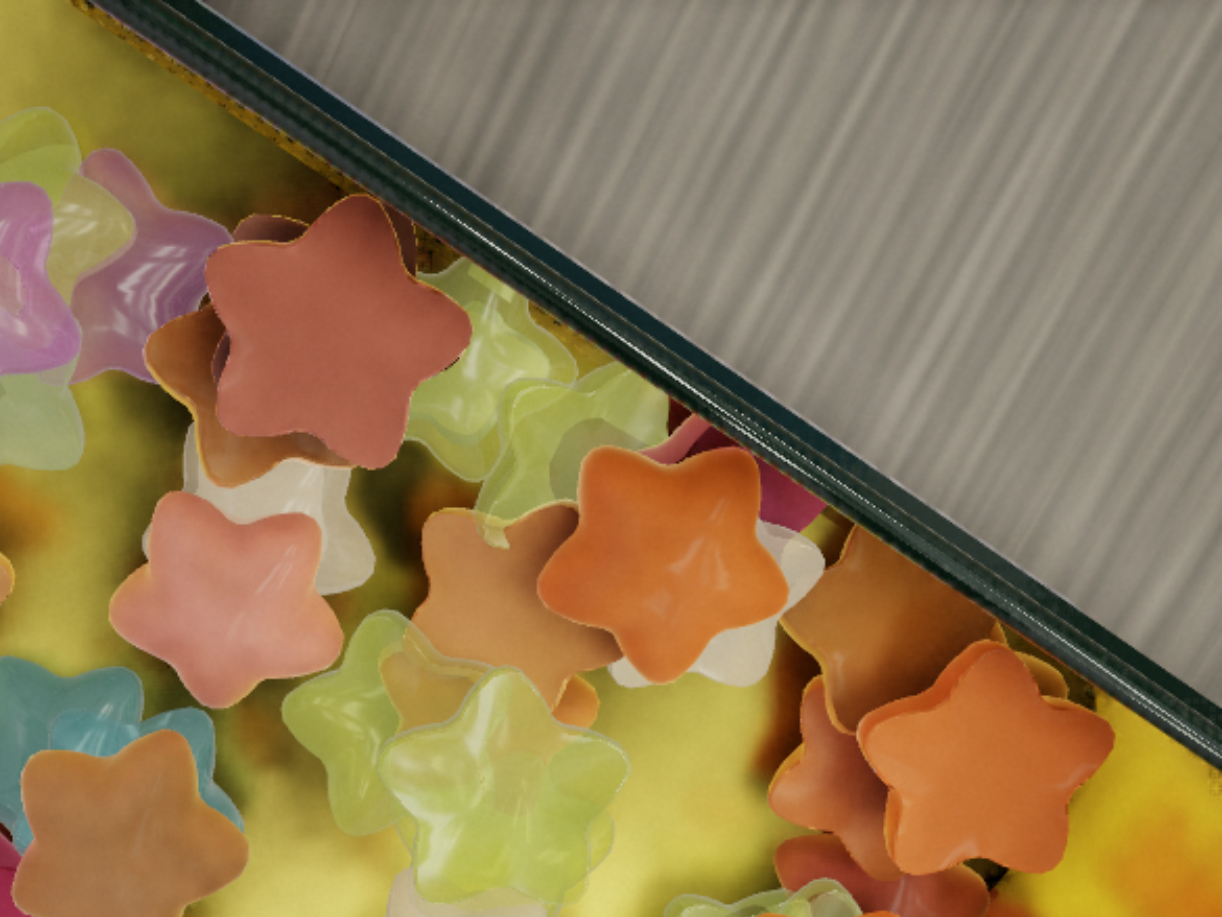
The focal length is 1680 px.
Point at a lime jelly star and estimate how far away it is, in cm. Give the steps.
Location: (514, 824)
Endpoints: (384, 782), (622, 786)
Size in pixels = √((622 − 384)² + (786 − 782)²) = 238 px
Physical size ≈ 1.9 cm
Depth = focal length × physical size / size in pixels = 1680 × 1.9 / 238 = 13.4 cm
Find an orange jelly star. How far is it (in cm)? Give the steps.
Location: (636, 567)
Endpoints: (547, 563), (778, 567)
Size in pixels = √((778 − 547)² + (567 − 563)²) = 231 px
Physical size ≈ 1.8 cm
Depth = focal length × physical size / size in pixels = 1680 × 1.8 / 231 = 13.1 cm
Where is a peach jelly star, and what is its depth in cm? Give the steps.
Location: (143, 805)
Endpoints: (33, 834), (250, 853)
Size in pixels = √((250 − 33)² + (853 − 834)²) = 218 px
Physical size ≈ 1.8 cm
Depth = focal length × physical size / size in pixels = 1680 × 1.8 / 218 = 13.9 cm
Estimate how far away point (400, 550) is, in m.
0.150
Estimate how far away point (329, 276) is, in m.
0.124
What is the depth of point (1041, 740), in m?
0.136
